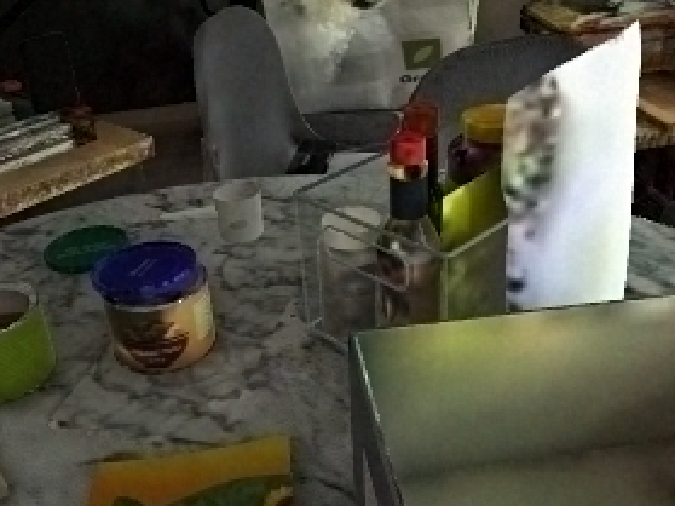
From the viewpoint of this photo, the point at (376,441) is 36.8 cm away.
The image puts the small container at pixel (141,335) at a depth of 59.0 cm.
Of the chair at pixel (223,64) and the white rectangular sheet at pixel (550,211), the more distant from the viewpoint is the chair.
